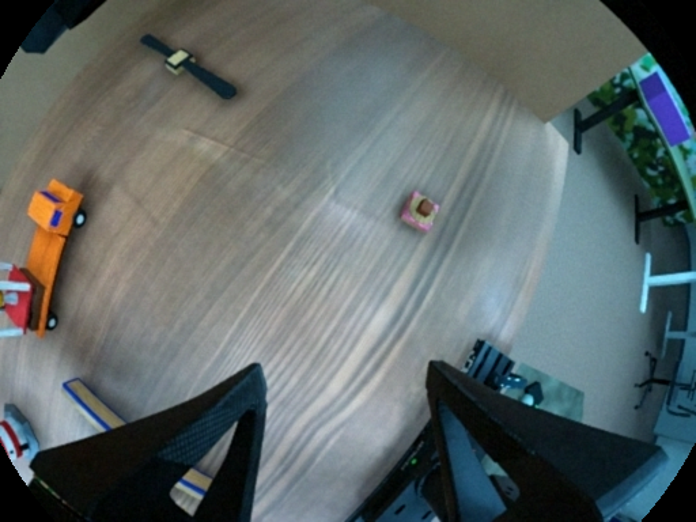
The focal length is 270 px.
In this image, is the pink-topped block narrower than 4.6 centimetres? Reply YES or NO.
YES
